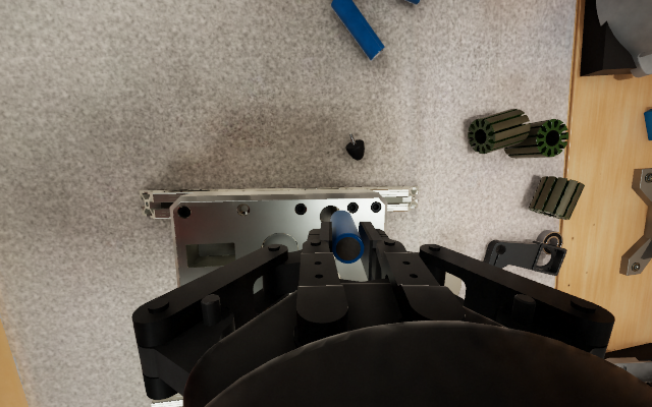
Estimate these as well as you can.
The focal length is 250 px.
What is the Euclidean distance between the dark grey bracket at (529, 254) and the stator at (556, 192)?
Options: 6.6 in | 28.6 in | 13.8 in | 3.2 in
3.2 in

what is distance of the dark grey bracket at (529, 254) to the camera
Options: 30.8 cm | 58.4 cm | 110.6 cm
30.8 cm

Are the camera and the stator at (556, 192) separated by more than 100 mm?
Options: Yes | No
Yes

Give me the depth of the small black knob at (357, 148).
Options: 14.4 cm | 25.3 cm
25.3 cm

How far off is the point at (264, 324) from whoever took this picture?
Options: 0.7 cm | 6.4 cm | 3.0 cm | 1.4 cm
6.4 cm

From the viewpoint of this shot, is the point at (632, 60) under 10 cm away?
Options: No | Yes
No

